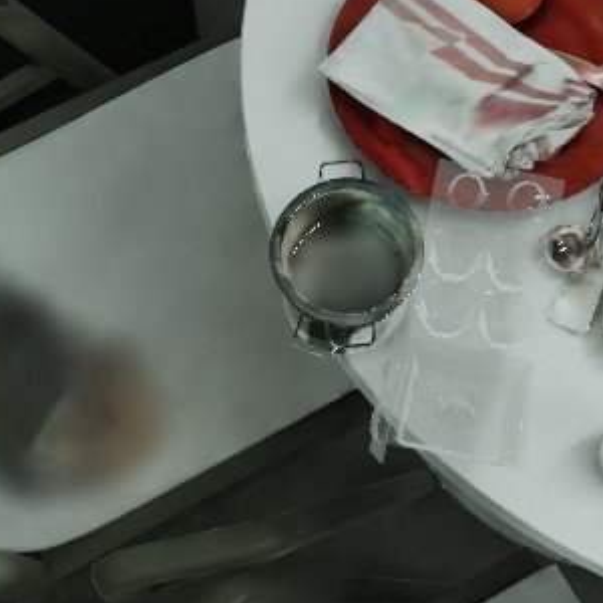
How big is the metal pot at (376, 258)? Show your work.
Physical span: about 10.5 cm
Edges: (287, 205), (403, 303)
Apparent span = sqrt((403 - 287)^2 + (303 - 205)^2) = 152 px
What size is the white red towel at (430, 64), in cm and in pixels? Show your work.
Physical span: about 16.5 cm
Edges: (362, 20), (542, 137)
Apparent span = sqrt((542 - 362)^2 + (137 - 20)^2) = 215 px
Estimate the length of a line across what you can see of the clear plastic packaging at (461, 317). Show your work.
Physical span: about 9.3 cm
Edges: (410, 310), (540, 328)
Apparent span = sqrt((540 - 410)^2 + (328 - 310)^2) = 131 px
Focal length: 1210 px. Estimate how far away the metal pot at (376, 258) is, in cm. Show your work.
Depth = focal length * physical span / apparent span = 1210 * 10.5 / 152 = 83.6 cm
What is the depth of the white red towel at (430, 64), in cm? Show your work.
Depth = focal length * physical span / apparent span = 1210 * 16.5 / 215 = 92.9 cm
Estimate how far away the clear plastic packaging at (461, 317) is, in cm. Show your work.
Depth = focal length * physical span / apparent span = 1210 * 9.3 / 131 = 85.9 cm
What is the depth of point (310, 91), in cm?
97.7
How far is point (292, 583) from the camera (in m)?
1.055
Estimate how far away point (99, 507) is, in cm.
111.6
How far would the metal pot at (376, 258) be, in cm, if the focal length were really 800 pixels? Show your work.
Depth = focal length * physical span / apparent span = 800 * 10.5 / 152 = 55.3 cm
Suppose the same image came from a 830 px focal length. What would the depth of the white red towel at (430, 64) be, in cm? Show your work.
Depth = focal length * physical span / apparent span = 830 * 16.5 / 215 = 63.7 cm
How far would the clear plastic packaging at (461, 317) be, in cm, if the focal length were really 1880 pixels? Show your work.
Depth = focal length * physical span / apparent span = 1880 * 9.3 / 131 = 133.5 cm
